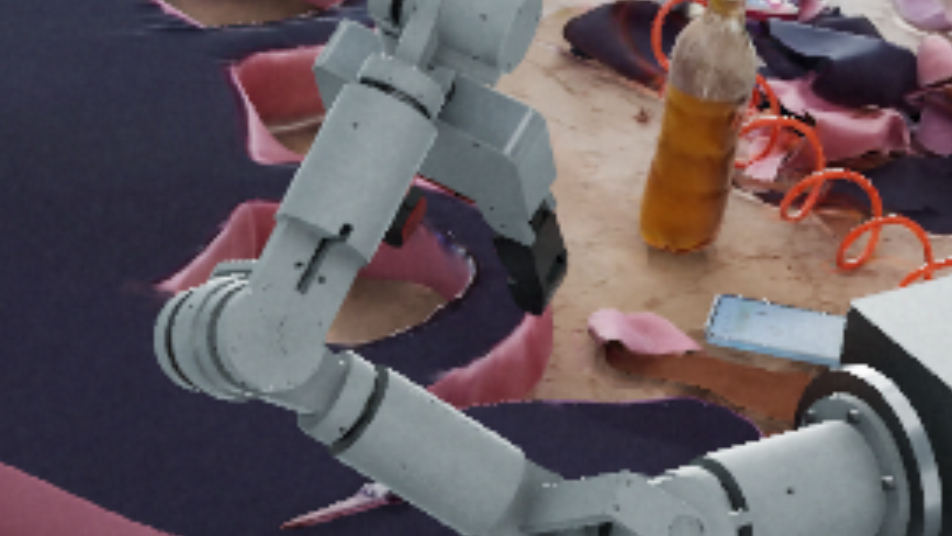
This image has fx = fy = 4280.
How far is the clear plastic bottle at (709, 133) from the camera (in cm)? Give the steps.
Actual size ≈ 7.1 cm
Opposite edges: (661, 123), (737, 139)
Size in pixels = √((737 − 661)² + (139 − 123)²) = 78 px
Depth = focal length × actual size ÷ size in pixels = 4280 × 7.1 ÷ 78 = 389.6 cm
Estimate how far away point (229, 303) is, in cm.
291.4
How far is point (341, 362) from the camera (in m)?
2.993
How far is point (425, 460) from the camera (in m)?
3.005
